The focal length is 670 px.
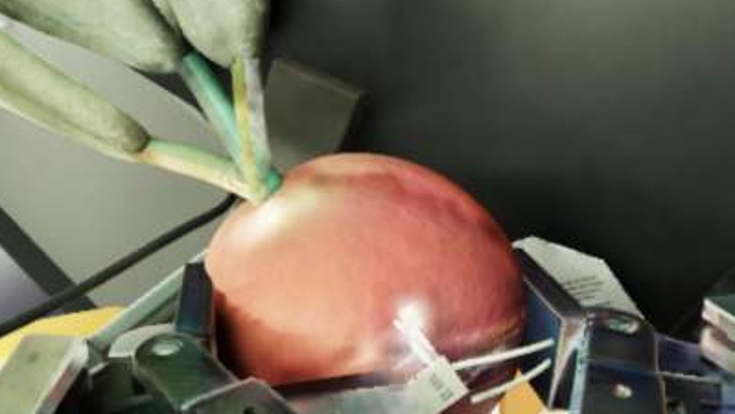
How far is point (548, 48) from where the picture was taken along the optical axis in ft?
0.652

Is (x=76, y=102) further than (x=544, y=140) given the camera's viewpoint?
No

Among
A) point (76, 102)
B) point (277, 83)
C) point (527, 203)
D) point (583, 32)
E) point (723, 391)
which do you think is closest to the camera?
point (723, 391)

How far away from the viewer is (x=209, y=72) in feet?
0.522

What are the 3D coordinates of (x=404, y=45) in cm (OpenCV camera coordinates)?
(1.1, -5.2, 22.0)

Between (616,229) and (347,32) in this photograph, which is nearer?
(616,229)

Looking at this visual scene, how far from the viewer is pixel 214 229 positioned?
164.8 cm

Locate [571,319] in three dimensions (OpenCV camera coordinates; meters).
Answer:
(0.039, 0.022, 0.135)

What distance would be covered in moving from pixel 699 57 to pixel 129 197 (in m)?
1.762

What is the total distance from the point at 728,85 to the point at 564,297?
0.078m

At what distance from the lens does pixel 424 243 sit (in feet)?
0.439

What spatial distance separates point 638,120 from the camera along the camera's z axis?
0.193m

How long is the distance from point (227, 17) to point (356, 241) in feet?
0.202

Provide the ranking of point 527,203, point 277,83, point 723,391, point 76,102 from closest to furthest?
point 723,391 → point 76,102 → point 527,203 → point 277,83

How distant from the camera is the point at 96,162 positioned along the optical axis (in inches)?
71.20

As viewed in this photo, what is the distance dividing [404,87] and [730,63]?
0.294 feet

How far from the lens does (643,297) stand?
20.7cm

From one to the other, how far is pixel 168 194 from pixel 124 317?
1.551 m

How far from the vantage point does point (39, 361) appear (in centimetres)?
10.1

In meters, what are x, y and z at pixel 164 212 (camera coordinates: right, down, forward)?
(-0.535, 0.014, 1.727)

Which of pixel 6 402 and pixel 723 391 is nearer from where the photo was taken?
pixel 6 402

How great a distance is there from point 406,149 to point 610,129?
0.211 feet

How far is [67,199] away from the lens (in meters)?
1.942
